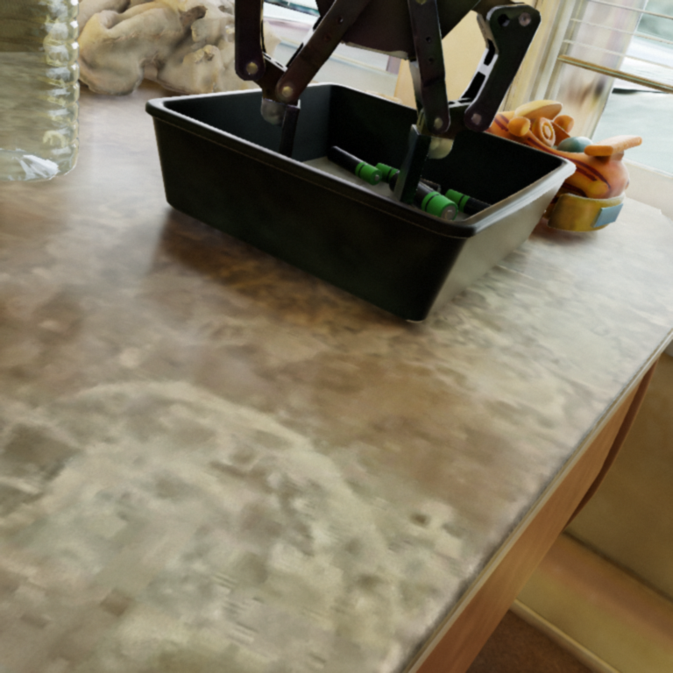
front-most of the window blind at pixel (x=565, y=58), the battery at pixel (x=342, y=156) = battery
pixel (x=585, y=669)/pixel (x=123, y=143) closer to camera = pixel (x=123, y=143)
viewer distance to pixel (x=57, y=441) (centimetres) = 18.3
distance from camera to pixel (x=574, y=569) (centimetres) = 79.7
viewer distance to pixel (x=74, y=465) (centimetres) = 17.6
